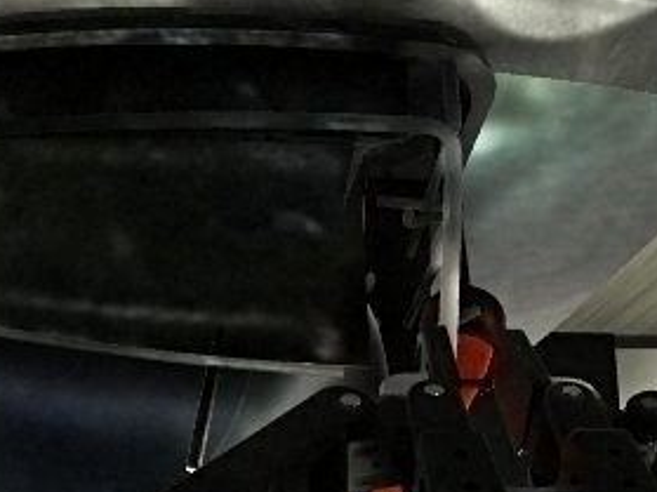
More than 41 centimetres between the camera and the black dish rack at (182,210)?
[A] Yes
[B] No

B

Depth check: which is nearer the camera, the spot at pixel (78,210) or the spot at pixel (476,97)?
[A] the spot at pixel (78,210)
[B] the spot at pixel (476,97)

A

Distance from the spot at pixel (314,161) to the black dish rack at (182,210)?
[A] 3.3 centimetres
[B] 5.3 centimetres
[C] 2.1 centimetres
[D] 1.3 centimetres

B

